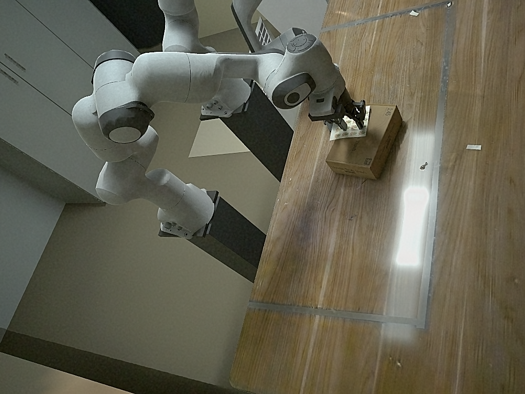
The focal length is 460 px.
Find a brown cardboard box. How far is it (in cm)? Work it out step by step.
Pixel: (364, 152)
Edges: (349, 174), (379, 103)
Span in the image = sqrt((379 - 349)**2 + (174 - 103)**2) = 77 px
Physical span ~ 22.1 cm
Depth = focal length * physical span / span in the image = 460 * 22.1 / 77 = 132.0 cm
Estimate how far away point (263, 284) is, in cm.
132.3
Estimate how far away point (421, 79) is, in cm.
139.0
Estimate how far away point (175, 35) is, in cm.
146.5
